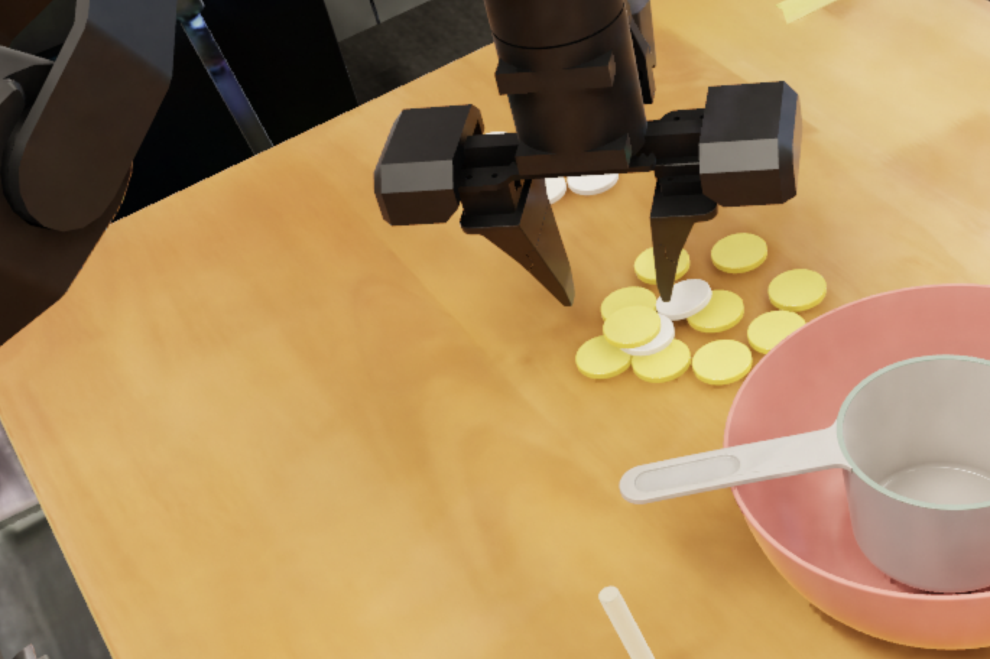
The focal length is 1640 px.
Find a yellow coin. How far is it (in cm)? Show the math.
Pixel: (639, 328)
Opposite edges: (602, 331), (660, 323)
Apparent span = √((660 - 602)² + (331 - 323)²) = 59 px
Actual span ≈ 2.8 cm
Distance = focal length · actual span / apparent span = 1640 · 2.8 / 59 = 77.8 cm
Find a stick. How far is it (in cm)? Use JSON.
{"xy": [613, 599], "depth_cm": 55.7}
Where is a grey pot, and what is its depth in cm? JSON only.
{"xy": [963, 518], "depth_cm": 60.2}
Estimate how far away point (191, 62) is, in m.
1.728
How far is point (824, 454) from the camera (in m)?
0.627
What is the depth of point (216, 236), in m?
0.942
